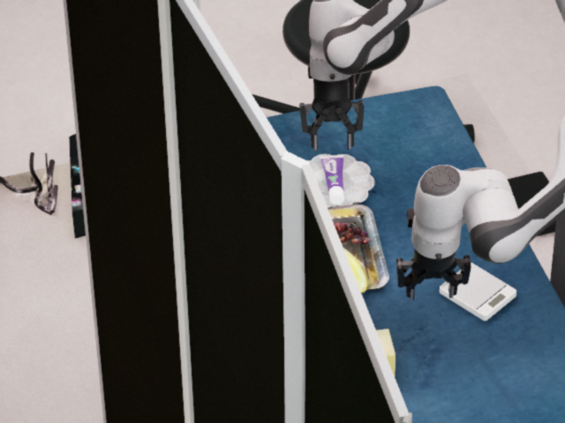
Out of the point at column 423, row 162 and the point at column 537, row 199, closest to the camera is the point at column 537, row 199.
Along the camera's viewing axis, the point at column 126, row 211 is 4.12 meters out.
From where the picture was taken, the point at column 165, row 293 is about 4.07 meters away.
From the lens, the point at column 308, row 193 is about 3.02 meters away.
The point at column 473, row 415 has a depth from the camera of 4.05 meters.
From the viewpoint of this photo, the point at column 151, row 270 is 4.10 meters away.
